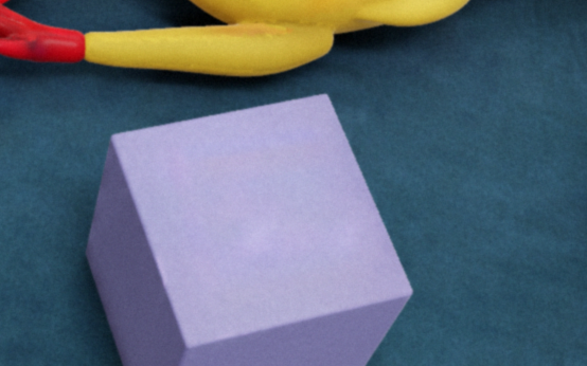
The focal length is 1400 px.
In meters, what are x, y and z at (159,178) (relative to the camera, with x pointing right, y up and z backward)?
(-0.039, 0.001, -0.409)

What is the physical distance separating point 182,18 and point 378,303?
0.172 metres

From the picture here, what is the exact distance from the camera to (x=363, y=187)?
1.395 feet

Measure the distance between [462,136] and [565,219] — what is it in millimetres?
50

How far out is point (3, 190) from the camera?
473 millimetres

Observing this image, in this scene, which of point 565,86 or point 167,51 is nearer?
point 167,51

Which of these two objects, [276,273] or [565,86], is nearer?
[276,273]

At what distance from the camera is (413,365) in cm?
47.7

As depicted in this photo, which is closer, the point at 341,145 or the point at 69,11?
the point at 341,145

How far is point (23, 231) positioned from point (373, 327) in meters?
0.125

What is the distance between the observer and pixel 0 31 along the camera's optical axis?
47.7cm

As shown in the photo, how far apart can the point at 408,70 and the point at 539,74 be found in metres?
0.056

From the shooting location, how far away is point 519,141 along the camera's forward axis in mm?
541

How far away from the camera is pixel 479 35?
565 mm

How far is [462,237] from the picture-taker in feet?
1.674

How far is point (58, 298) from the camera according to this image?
45.7 centimetres

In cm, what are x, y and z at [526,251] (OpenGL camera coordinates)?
(8.5, -2.5, -51.4)
